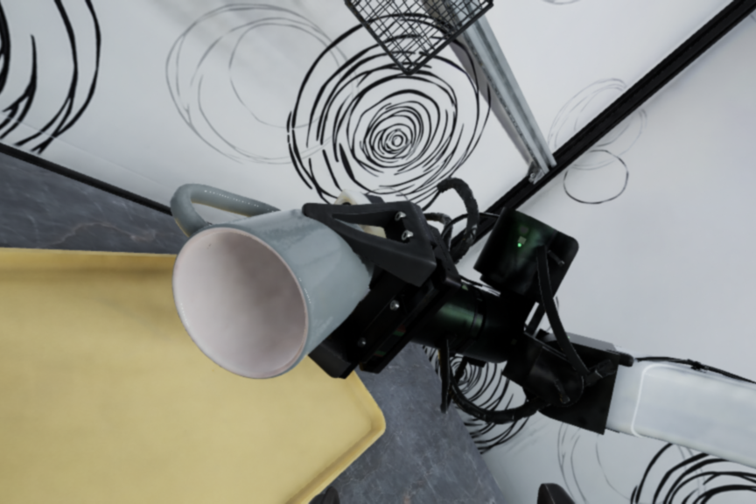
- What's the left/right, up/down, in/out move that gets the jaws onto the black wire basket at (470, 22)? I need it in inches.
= right: 1.0; up: 5.2; forward: 12.0
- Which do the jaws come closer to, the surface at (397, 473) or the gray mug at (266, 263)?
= gray mug at (266, 263)
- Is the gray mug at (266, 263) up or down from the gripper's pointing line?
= down
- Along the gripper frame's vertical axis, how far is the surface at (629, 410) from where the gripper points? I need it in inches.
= down: 4.9
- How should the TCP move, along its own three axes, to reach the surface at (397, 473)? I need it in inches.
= left: 1.9; down: 13.3; forward: 11.4
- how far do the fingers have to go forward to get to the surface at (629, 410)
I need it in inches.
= 6.4
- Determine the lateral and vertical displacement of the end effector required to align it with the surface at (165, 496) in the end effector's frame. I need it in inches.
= left: 7.1; down: 6.6
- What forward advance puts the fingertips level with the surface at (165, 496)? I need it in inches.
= 5.2
